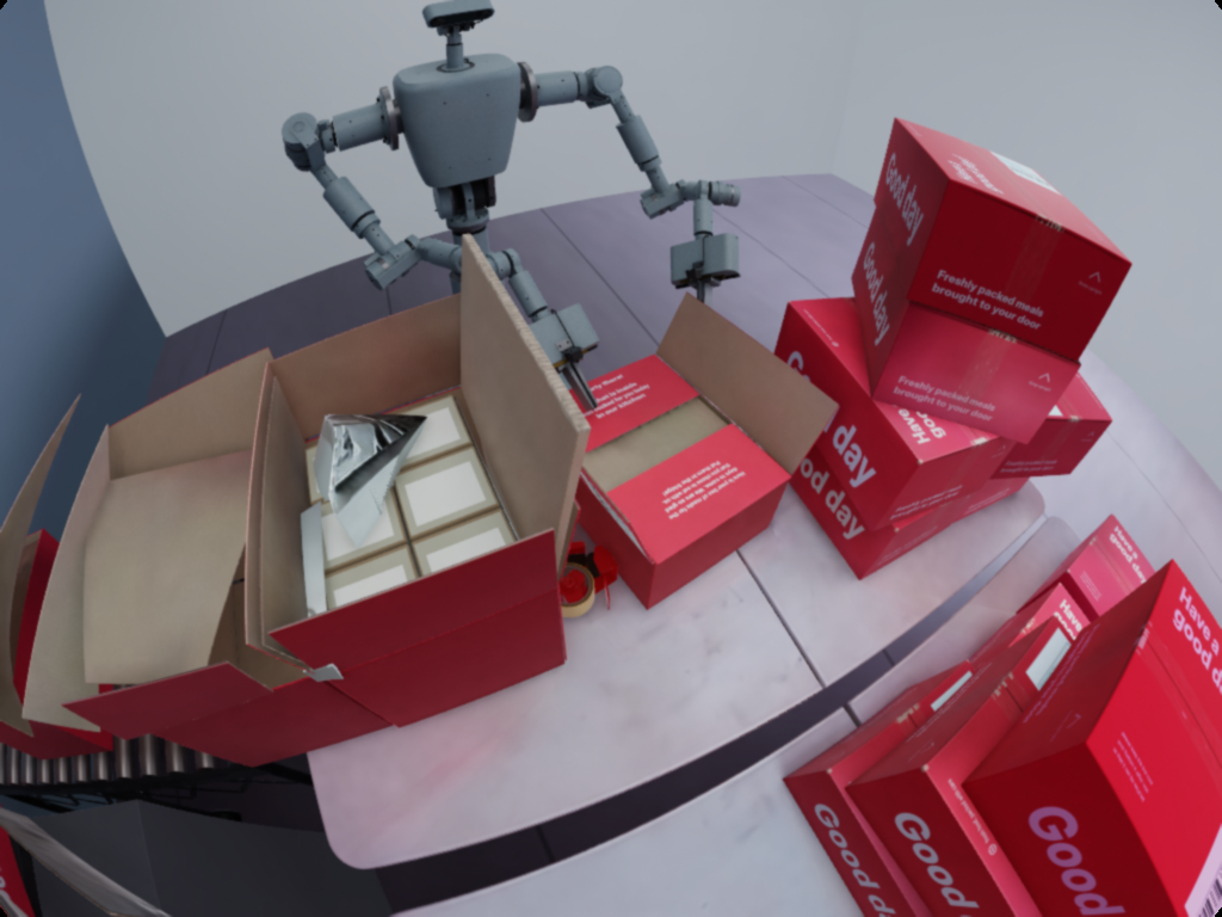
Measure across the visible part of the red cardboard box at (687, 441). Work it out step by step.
True span ≈ 48.3 cm
Edges: (583, 529), (784, 361)
Apparent span = √((784 − 583)² + (529 − 361)²) = 262 px
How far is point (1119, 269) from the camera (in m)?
0.43
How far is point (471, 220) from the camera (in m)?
1.29
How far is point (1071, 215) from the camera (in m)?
0.49
